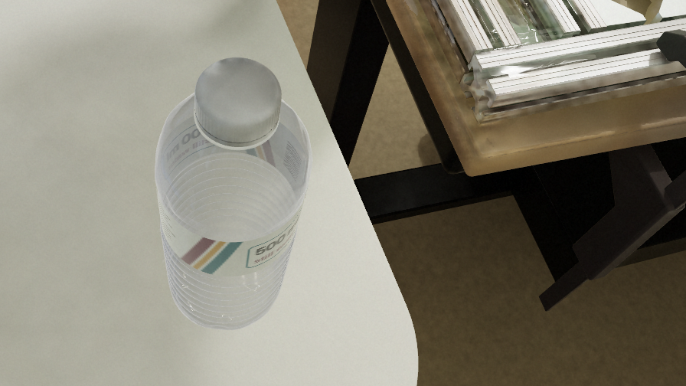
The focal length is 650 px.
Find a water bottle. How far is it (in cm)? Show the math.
Location: (242, 215)
Opposite edges: (158, 207), (299, 218)
Apparent size = √((299 − 158)² + (218 − 207)²) = 141 px
True size ≈ 5.7 cm
Distance from the camera = focal length × true size / apparent size = 650 × 5.7 / 141 = 26.3 cm
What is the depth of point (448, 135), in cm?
49.8
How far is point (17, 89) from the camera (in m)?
0.432
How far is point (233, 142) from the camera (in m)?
0.222
